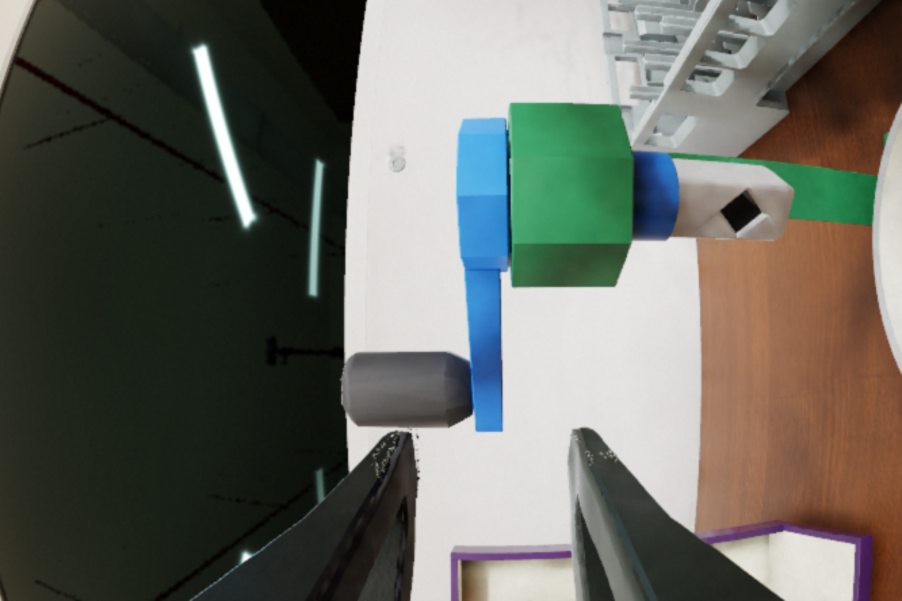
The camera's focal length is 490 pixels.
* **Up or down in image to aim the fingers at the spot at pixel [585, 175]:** up
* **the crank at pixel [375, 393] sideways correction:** left 0.028 m
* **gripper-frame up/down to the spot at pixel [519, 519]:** down 0.362 m
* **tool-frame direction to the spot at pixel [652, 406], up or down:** down
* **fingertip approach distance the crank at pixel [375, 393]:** 0.020 m
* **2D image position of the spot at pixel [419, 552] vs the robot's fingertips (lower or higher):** lower
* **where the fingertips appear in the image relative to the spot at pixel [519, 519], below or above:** above
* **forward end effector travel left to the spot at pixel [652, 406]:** 0.316 m
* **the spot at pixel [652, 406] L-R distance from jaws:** right 0.162 m
